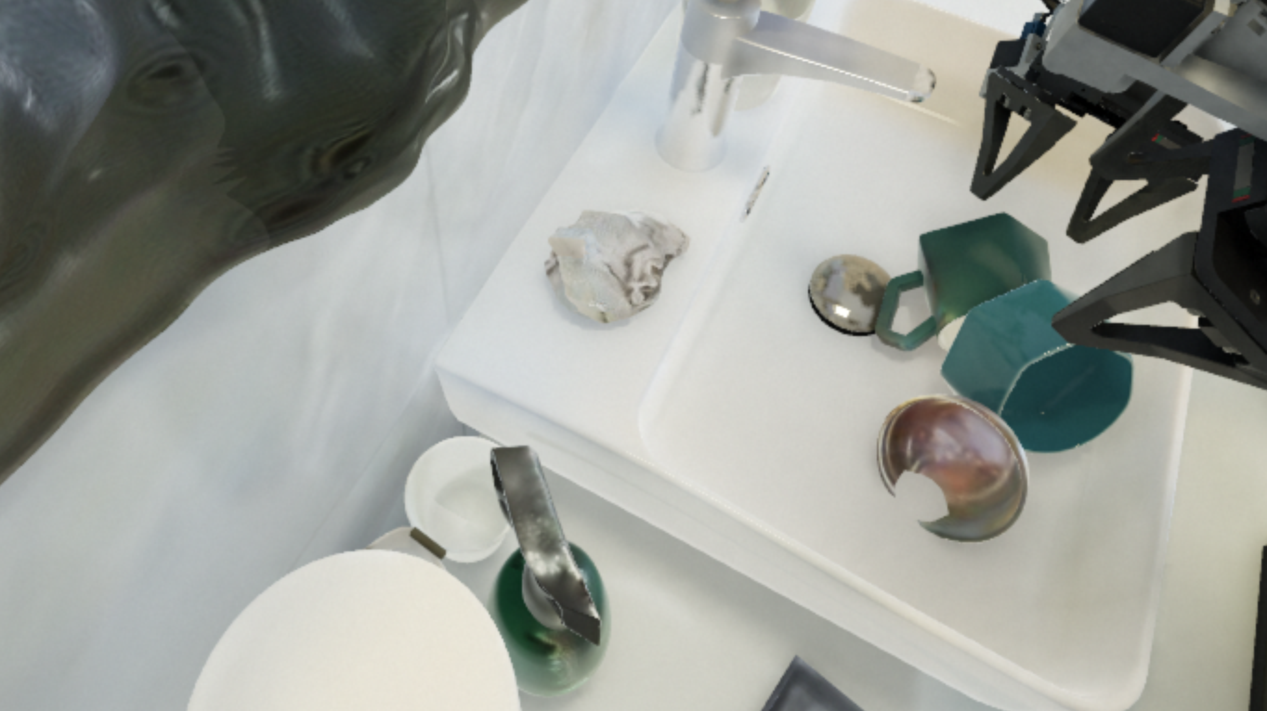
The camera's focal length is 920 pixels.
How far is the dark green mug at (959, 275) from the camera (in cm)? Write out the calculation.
Real span ~ 13.0 cm
Opposite edges: (875, 331), (1031, 228)
Span in the image = sqrt((1031 - 875)**2 + (331 - 228)**2) = 187 px
Depth = focal length * real span / span in the image = 920 * 13.0 / 187 = 64.0 cm
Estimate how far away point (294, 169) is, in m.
0.267
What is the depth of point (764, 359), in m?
0.673
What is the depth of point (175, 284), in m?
0.267
